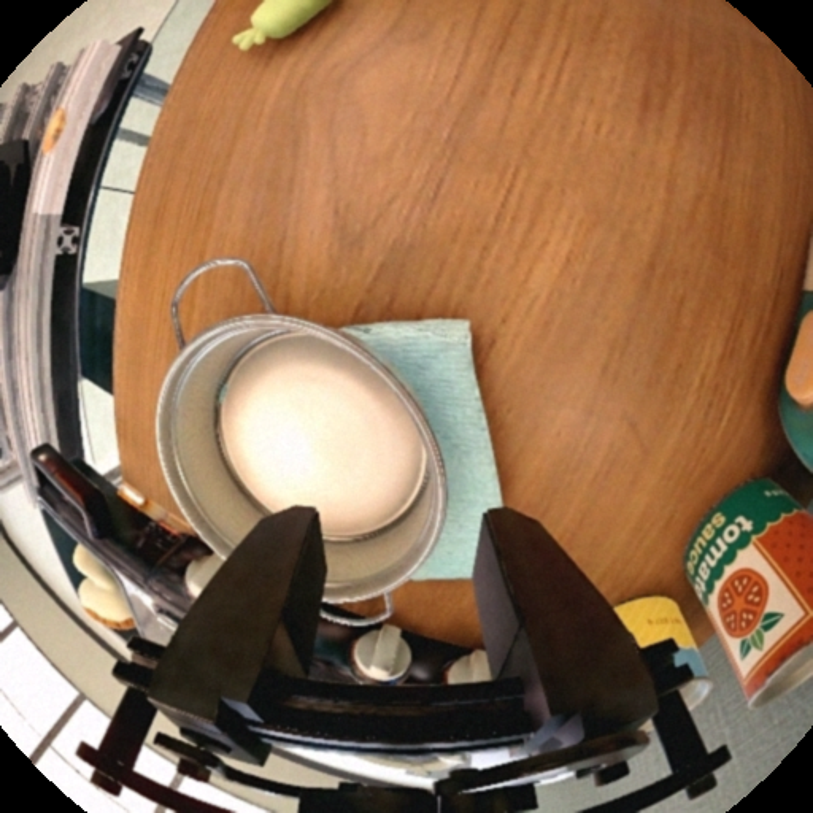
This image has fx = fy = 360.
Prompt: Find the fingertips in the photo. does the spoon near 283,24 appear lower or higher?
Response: higher

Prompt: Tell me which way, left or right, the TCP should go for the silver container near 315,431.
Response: left

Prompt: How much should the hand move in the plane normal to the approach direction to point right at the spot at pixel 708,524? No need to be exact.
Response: right: 0.13 m, down: 0.03 m

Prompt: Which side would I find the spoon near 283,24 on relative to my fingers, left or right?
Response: left

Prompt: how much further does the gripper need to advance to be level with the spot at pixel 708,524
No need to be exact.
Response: about 0.02 m

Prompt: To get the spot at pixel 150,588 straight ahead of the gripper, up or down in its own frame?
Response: down

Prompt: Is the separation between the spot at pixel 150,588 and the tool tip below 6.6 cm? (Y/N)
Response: N

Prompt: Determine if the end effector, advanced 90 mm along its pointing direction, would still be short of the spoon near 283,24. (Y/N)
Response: N

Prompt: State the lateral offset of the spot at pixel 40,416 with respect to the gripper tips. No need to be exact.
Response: left: 0.30 m

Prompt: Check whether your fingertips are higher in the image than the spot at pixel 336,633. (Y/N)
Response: Y

